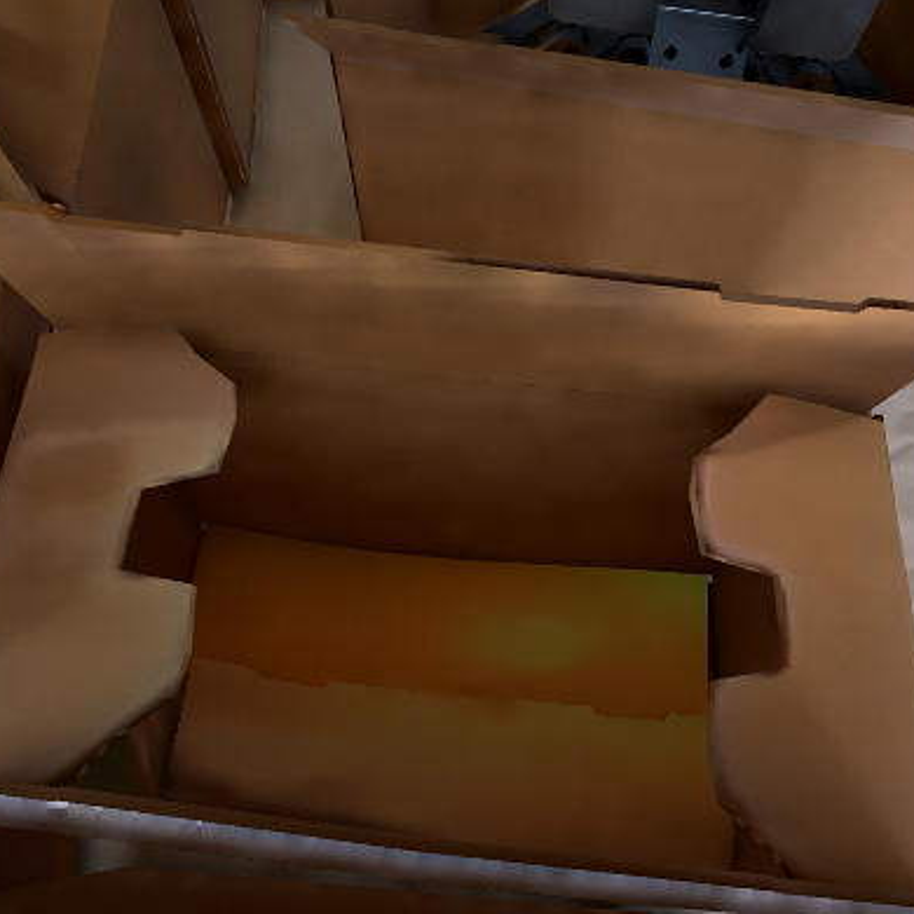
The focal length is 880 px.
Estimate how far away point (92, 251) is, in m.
0.17
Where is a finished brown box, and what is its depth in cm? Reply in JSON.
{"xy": [357, 671], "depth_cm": 30.4}
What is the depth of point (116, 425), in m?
0.19
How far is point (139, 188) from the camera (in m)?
0.27
